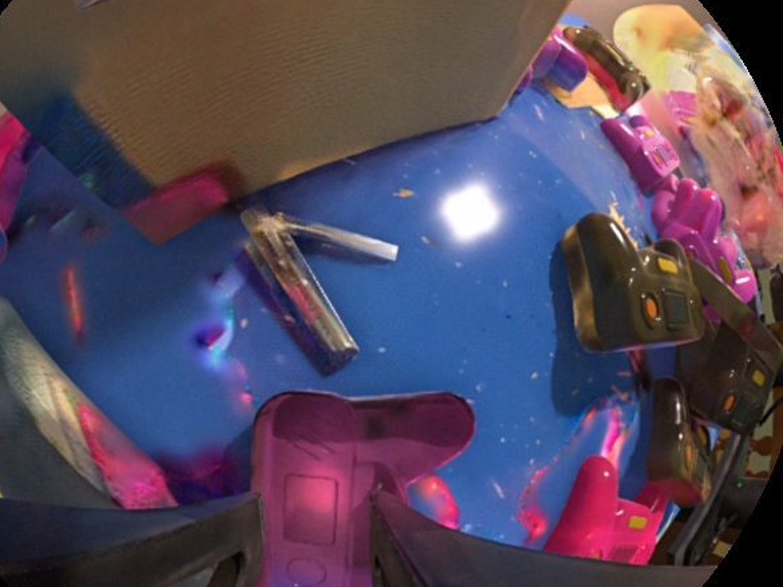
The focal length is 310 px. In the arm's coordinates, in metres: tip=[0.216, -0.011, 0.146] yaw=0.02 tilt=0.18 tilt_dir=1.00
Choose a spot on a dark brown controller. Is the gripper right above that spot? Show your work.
Dark brown controller: at (644, 310)
Going straight down, the gripper lands at: (319, 459)
Error right in the image ≈ 0.148 m
Error up in the image ≈ 0.056 m
Image right, in the arm's axes = (cos(yaw), sin(yaw)) = (cos(0.02), sin(0.02)) = (1.000, 0.020)
Image up, in the arm's axes = (-sin(yaw), cos(yaw)) = (-0.020, 1.000)
Move = error right * image right + error up * image up = 0.148 * (1.000, 0.020) + 0.056 * (-0.020, 1.000) = (0.147, 0.059) m
Target = tip + move = (0.216, -0.011) + (0.147, 0.059) = (0.363, 0.048) m
Length of the move = sqrt(0.147^2 + 0.059^2) = 0.158 m
Lined up (within 0.02 m)? 0.158 >= 0.02, so no
